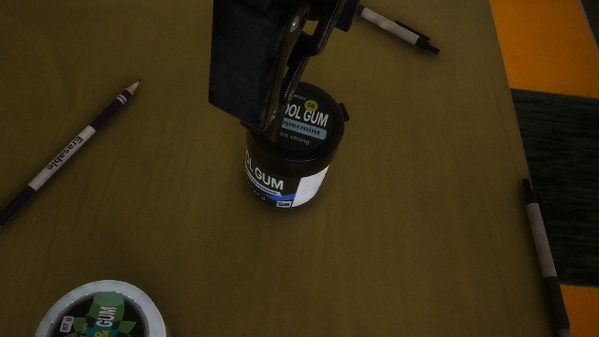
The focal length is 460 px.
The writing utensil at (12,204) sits 33 cm from the camera.
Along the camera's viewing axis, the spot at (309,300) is 33 cm out.
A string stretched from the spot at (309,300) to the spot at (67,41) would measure 30 cm.
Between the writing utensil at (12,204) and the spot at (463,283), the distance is 33 cm.
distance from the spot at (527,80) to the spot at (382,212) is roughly 133 cm
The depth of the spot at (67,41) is 40 cm.
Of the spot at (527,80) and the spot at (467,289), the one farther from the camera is the spot at (527,80).
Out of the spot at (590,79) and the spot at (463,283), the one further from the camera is the spot at (590,79).
